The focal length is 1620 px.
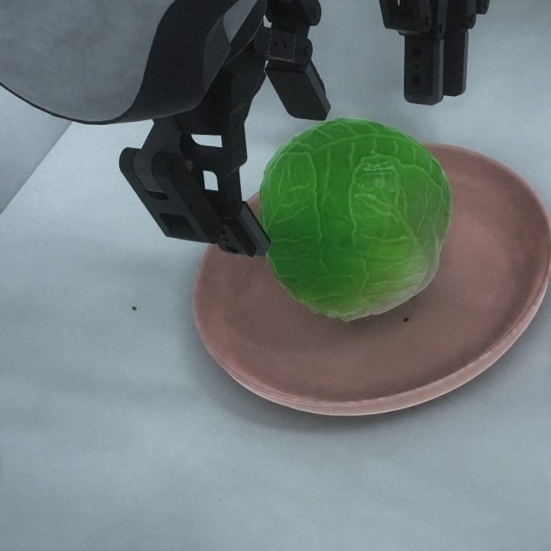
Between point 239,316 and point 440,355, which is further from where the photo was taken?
point 239,316

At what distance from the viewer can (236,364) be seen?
873 millimetres

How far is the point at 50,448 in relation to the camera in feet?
2.92

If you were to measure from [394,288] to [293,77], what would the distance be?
0.424 feet

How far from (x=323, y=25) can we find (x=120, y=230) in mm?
218

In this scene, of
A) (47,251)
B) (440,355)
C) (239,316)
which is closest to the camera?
(440,355)

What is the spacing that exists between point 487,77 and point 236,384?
27.7 cm

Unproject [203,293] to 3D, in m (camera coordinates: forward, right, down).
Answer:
(0.912, -0.041, 0.010)

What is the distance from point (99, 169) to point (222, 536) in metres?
0.33

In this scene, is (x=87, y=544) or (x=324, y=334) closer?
(x=87, y=544)

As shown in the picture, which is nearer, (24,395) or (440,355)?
(440,355)

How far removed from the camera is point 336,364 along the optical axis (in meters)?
0.88

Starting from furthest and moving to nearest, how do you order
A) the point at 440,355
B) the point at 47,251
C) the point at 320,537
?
the point at 47,251, the point at 440,355, the point at 320,537

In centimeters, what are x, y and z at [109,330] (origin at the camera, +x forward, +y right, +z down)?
(94.6, -9.7, 3.2)

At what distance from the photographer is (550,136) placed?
3.179ft

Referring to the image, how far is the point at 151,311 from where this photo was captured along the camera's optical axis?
94.9 centimetres

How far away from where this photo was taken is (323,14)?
3.670 feet

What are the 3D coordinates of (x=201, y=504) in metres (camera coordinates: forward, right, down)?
(0.835, -0.038, 0.118)

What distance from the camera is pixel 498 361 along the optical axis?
85.3cm

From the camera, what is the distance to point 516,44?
1041 mm

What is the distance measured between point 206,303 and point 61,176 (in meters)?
0.20

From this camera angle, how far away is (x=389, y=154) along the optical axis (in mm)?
823

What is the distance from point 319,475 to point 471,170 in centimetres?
21.4
